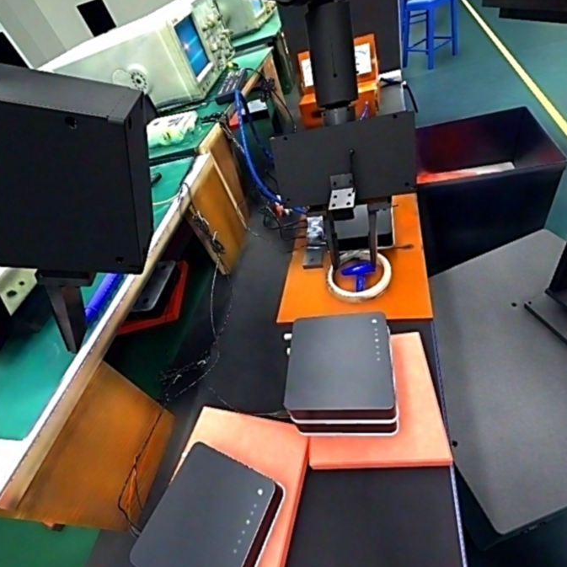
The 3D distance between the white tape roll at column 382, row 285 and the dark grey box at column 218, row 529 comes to 0.330 metres.
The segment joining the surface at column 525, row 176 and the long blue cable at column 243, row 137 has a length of 0.932 metres.
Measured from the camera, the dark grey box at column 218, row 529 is 0.295 metres away.
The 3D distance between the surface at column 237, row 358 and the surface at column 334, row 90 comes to 0.353 metres.
